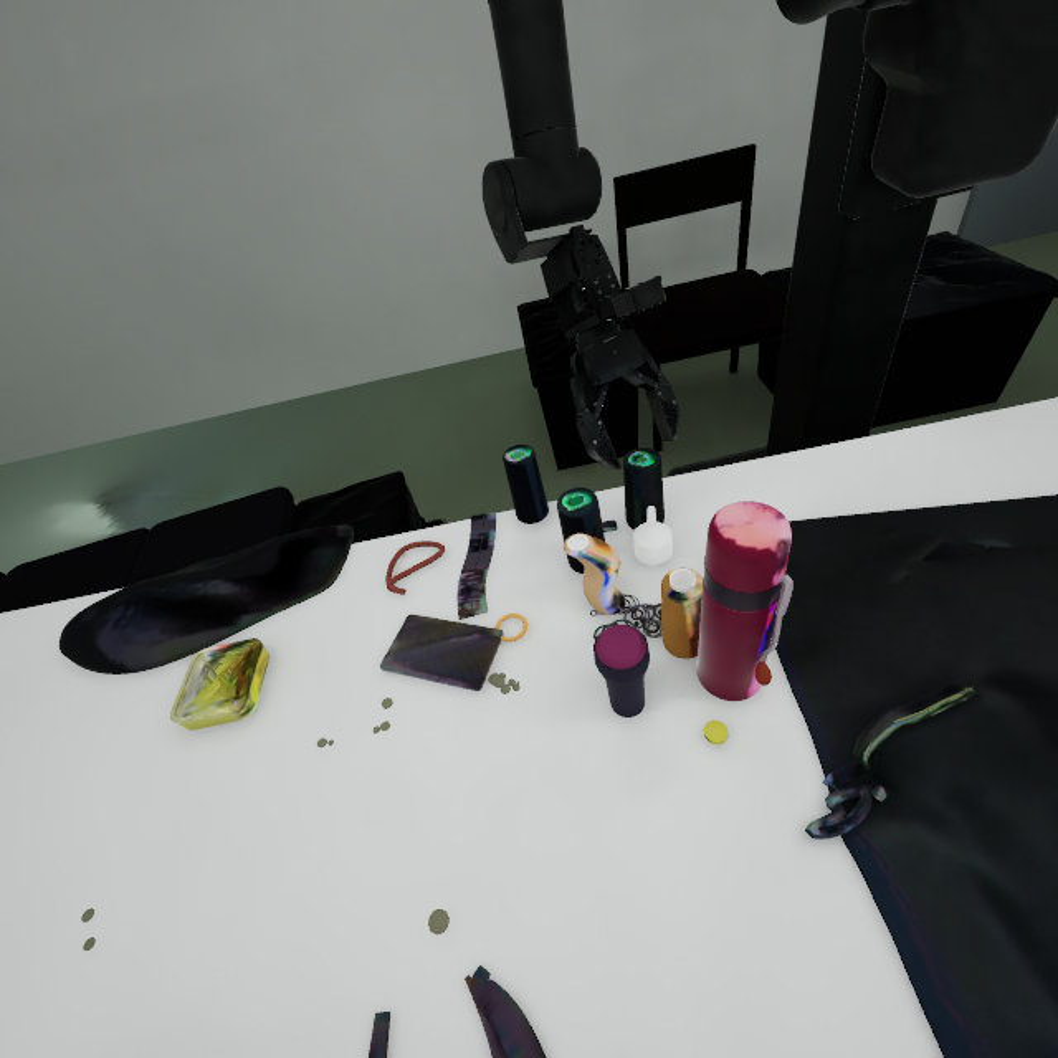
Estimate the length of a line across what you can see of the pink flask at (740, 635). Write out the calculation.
Physical span ≈ 7.1 cm
Opposite edges: (699, 631), (778, 640)
Span in the image = √((778 − 699)² + (640 − 631)²) = 80 px
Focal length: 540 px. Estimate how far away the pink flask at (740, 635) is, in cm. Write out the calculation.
Depth = focal length × physical span ÷ span in the image = 540 × 7.1 ÷ 80 = 47.9 cm
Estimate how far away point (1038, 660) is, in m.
0.55
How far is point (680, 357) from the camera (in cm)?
173.2
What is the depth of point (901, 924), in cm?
42.1
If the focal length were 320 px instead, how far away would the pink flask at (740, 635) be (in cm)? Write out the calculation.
Depth = focal length × physical span ÷ span in the image = 320 × 7.1 ÷ 80 = 28.4 cm
